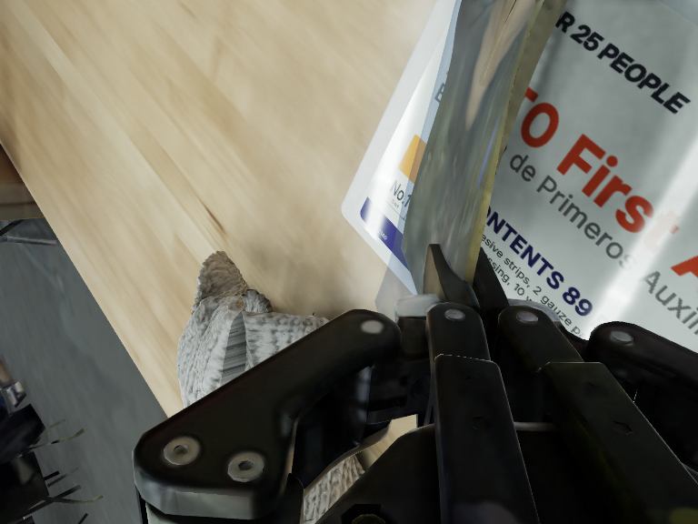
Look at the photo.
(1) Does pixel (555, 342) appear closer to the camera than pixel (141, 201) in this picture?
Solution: Yes.
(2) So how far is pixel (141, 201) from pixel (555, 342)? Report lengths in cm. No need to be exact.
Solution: 42 centimetres.
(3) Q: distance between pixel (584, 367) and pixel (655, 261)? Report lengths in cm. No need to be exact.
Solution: 8 centimetres.
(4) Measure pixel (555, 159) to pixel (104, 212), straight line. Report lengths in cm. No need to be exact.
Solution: 46 centimetres.
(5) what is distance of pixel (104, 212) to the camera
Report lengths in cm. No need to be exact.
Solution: 54 centimetres.
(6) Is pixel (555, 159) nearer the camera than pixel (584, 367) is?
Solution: No.
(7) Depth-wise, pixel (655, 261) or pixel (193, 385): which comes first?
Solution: Pixel (655, 261).
